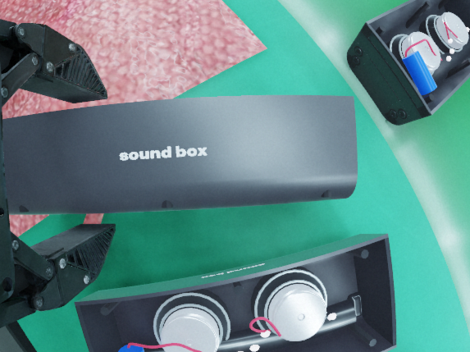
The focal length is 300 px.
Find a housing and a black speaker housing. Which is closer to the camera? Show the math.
Housing: at (454, 36), depth ~ 21.2 cm
Black speaker housing: at (147, 176), depth ~ 15.3 cm
Compare the depths: 15.3 < 21.2
Closer: black speaker housing
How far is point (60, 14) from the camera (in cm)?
26.1
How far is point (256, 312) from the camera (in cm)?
21.1
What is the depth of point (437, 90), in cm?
22.5
